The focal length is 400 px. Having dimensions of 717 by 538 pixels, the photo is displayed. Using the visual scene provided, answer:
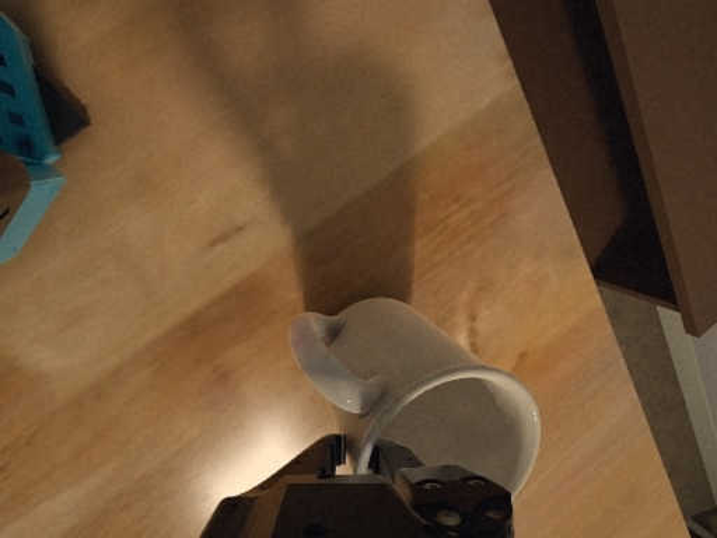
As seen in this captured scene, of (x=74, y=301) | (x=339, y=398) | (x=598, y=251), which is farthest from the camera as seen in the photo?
(x=598, y=251)

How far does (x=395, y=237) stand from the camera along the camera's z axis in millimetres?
245

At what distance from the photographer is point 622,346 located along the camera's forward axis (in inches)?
58.31

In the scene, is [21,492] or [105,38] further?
[21,492]

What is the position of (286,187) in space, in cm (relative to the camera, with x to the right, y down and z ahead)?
(-3.9, -4.4, 21.6)

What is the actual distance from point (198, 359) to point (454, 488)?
7.02 inches

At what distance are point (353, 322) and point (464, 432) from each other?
2.94 inches

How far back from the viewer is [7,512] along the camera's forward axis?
213 millimetres

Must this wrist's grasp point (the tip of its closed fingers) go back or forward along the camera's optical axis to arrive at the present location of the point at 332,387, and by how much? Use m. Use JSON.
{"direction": "back", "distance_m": 0.031}

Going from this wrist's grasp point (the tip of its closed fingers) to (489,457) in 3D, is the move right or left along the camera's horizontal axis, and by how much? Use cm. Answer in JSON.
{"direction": "right", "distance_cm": 5.0}

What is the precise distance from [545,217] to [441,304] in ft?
0.31

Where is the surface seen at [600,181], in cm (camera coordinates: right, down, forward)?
(66.8, -24.2, 111.4)

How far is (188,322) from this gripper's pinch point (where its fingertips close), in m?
0.12

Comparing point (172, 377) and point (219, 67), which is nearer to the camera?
point (219, 67)

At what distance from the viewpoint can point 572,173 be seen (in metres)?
1.07

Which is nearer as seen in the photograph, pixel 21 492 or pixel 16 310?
pixel 16 310

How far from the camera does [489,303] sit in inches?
11.09

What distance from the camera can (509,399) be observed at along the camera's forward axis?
162mm

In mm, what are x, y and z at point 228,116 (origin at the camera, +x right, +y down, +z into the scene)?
(-64, -75, 198)

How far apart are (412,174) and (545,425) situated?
0.795 ft

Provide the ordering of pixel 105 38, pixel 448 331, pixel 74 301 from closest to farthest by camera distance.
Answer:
pixel 105 38
pixel 74 301
pixel 448 331

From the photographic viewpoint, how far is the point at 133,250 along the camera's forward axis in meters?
0.20

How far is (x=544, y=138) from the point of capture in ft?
3.34

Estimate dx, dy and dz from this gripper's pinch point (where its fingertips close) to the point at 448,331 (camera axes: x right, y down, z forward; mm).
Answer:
(55, -27, 112)

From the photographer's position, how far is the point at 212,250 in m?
0.21

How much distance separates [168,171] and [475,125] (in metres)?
0.17

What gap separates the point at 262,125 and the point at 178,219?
0.06 m
